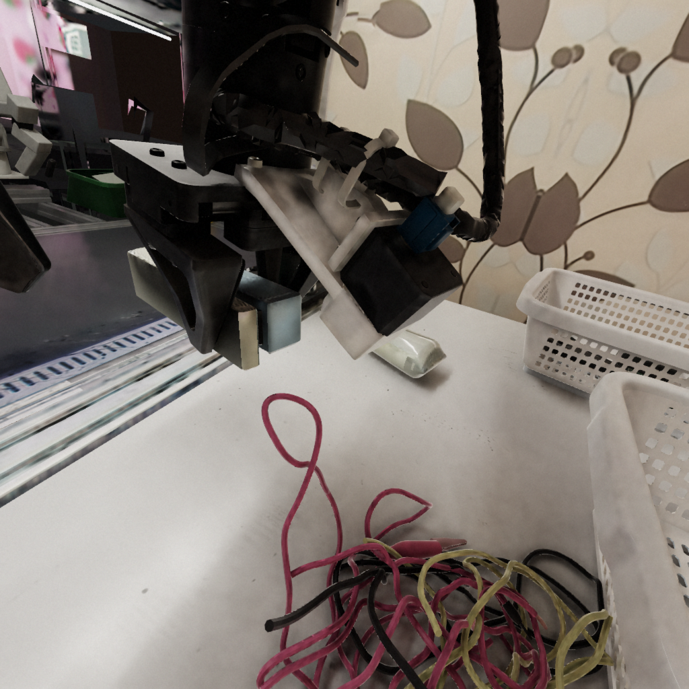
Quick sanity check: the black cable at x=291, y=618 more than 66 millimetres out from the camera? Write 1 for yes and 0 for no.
1
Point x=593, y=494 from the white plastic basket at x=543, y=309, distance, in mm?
270 millimetres.
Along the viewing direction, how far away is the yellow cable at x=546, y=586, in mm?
195 millimetres.
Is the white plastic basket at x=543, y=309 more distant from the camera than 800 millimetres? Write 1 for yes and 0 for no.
0
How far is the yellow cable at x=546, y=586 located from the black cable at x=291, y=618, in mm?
154 millimetres.
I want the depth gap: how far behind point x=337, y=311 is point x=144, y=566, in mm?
64 millimetres.
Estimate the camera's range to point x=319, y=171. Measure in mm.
129 millimetres.
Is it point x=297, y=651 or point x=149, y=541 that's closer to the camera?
Point x=297, y=651.
